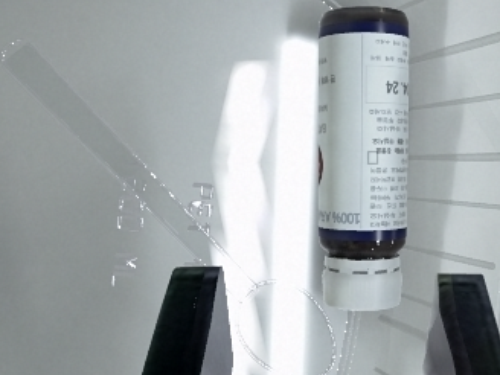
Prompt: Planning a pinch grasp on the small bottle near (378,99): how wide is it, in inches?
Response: 0.9 inches.

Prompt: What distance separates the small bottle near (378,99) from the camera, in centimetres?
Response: 18.2 centimetres.

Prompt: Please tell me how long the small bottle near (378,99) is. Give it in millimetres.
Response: 64 millimetres.

